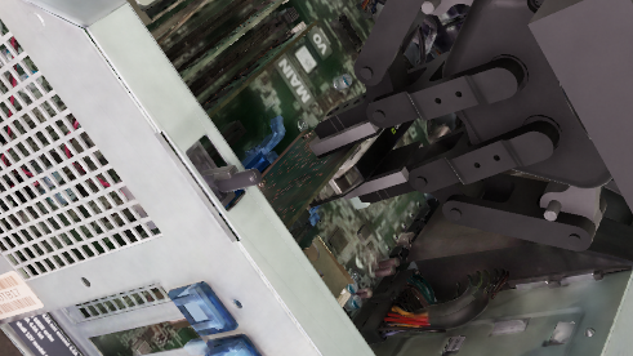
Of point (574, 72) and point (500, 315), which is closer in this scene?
point (574, 72)

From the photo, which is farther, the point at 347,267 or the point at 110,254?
the point at 347,267

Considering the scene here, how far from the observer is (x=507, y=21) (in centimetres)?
28.8

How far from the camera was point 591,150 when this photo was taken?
300 millimetres

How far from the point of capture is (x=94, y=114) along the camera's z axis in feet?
0.750

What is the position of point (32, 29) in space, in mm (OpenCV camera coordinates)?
(-73, -38, 221)

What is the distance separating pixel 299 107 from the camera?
47.7cm

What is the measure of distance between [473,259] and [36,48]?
0.280 m

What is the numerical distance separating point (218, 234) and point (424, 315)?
9.01 inches

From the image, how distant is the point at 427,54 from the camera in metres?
0.572

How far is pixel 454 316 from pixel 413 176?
113 millimetres

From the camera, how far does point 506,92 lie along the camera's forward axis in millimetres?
293

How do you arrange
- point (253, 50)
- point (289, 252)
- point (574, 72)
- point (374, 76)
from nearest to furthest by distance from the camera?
point (574, 72)
point (289, 252)
point (374, 76)
point (253, 50)

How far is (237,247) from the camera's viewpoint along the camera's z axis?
231 millimetres

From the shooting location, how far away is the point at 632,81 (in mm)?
207

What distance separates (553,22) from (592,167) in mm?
109

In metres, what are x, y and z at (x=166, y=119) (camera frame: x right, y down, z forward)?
(-0.039, -0.015, 0.222)
